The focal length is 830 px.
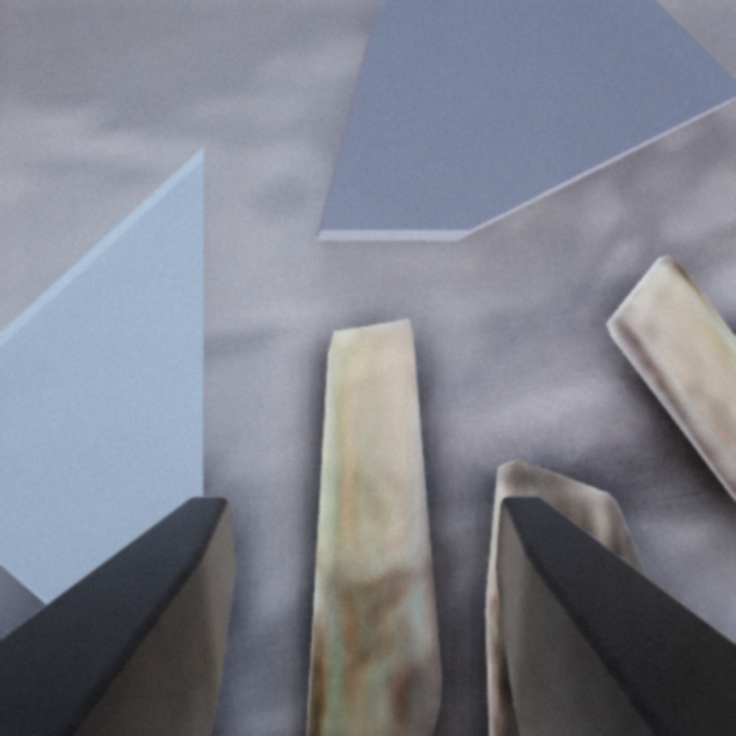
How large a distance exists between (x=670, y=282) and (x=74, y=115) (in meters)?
0.085

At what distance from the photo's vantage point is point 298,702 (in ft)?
0.339

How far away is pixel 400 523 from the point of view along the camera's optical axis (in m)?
0.106

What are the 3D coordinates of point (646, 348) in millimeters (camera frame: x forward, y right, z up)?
(109, 37, 3)

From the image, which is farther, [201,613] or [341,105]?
[341,105]

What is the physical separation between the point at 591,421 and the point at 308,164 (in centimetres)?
5.5

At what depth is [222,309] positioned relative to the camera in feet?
0.375

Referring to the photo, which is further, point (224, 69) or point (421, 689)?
point (224, 69)

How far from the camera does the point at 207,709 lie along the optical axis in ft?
0.256

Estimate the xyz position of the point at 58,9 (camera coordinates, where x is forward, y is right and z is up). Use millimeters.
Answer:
(116, -43, 50)

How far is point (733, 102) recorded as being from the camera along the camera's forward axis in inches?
5.59

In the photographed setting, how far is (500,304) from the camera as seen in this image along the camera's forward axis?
0.406 feet

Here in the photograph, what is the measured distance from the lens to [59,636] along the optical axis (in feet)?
0.199

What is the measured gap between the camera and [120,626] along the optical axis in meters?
0.062

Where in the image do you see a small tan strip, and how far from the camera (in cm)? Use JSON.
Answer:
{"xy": [679, 342], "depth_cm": 11.2}

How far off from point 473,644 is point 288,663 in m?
0.025

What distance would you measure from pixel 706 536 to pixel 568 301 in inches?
1.57
